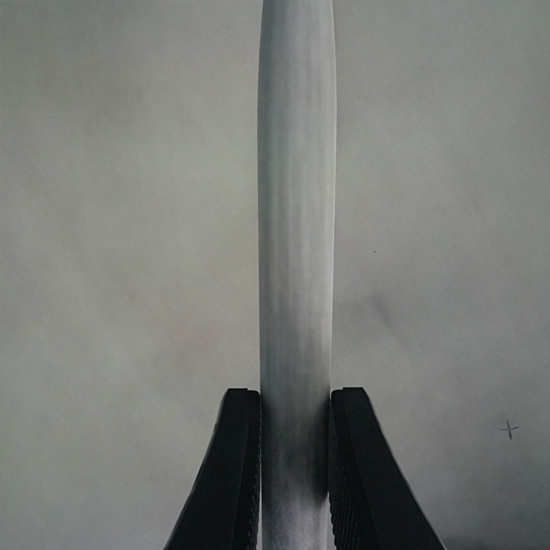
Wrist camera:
- Please identify which of the wooden drumstick at (x=285, y=170) and the spot at pixel (x=63, y=512) is nearest the camera.
[A] the wooden drumstick at (x=285, y=170)
[B] the spot at pixel (x=63, y=512)
- [A] the wooden drumstick at (x=285, y=170)
- Please identify which of the spot at pixel (x=275, y=422) and the spot at pixel (x=63, y=347) is nearest the camera.
[A] the spot at pixel (x=275, y=422)
[B] the spot at pixel (x=63, y=347)
- [A] the spot at pixel (x=275, y=422)
- Please identify which of the spot at pixel (x=306, y=64) and the spot at pixel (x=4, y=456) is nearest the camera.
[A] the spot at pixel (x=306, y=64)
[B] the spot at pixel (x=4, y=456)
- [A] the spot at pixel (x=306, y=64)
- If I'm looking through this camera, how far away is the spot at pixel (x=511, y=238)?
[A] 100 mm
[B] 214 mm
- [B] 214 mm
- Measure the wooden drumstick at (x=285, y=170) to the spot at pixel (x=4, y=456), straight line.
[A] 1570 mm
[B] 427 mm
[C] 222 mm
[D] 818 mm
- [C] 222 mm
